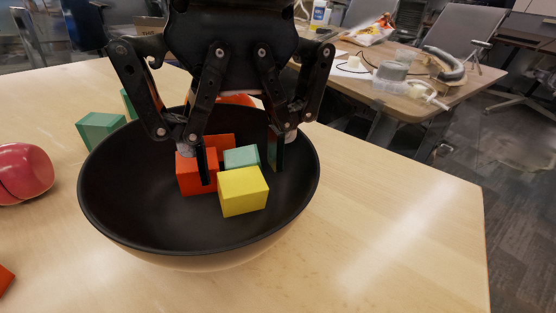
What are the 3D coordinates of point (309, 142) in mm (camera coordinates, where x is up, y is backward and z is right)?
(12, -205, 28)

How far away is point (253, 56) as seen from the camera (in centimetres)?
14.4

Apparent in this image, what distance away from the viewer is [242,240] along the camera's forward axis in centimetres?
19.1

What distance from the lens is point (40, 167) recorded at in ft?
0.67

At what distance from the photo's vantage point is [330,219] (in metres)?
0.22

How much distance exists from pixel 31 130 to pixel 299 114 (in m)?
0.34

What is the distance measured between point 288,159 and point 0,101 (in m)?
0.42

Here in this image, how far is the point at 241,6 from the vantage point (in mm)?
132

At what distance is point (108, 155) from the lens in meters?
0.18

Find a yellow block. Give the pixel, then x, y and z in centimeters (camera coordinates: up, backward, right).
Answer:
(235, 187), at (-2.6, -19.5, -3.5)

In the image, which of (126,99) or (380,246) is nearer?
(380,246)

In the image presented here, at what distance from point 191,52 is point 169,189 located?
0.14 metres

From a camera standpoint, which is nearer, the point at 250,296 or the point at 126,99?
the point at 250,296

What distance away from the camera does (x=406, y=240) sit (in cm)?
21.2

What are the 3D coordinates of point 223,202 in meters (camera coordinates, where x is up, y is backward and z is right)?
(-0.038, -0.189, -0.044)

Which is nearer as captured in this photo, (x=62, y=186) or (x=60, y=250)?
(x=60, y=250)

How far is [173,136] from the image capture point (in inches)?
6.17

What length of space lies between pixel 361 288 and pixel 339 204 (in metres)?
0.08
